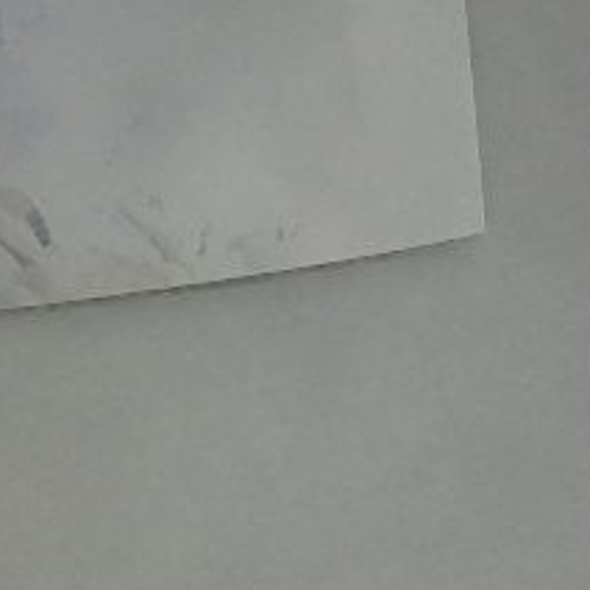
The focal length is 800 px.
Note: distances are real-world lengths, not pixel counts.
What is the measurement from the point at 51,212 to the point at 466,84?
8.4 centimetres

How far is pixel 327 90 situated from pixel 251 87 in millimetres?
14

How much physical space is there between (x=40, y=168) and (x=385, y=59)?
6.8 cm

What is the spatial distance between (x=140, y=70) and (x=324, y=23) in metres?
0.035

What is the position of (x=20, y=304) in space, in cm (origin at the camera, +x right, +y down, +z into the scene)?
(-5.3, 0.2, 15.0)

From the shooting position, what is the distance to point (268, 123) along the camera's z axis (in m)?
0.162

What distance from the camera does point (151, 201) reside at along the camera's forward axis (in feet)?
0.511

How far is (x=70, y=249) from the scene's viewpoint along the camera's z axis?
5.99 inches

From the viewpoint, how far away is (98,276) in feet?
0.504

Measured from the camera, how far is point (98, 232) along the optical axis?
0.153 metres

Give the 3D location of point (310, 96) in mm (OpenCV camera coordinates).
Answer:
(1, -36, 164)

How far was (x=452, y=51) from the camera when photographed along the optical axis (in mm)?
172

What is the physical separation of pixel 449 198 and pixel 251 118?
4.3 cm

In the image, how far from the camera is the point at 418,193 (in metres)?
0.171

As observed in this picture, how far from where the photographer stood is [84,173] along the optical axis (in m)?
0.153

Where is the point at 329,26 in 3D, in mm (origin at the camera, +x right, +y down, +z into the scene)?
(5, -48, 164)

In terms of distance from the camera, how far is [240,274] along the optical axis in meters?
0.161
